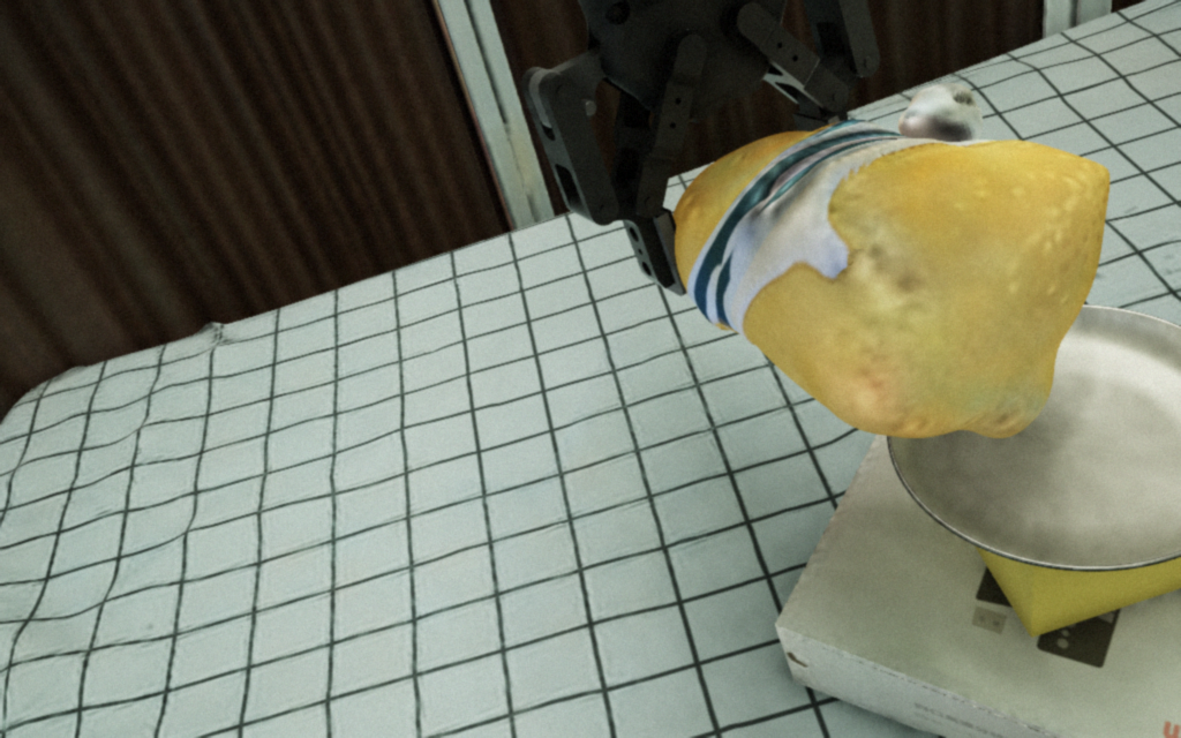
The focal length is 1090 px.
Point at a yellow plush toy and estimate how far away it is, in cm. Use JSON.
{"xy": [837, 223], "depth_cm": 33.4}
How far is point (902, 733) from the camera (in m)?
0.478
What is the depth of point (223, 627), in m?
0.616
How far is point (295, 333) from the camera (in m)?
0.814
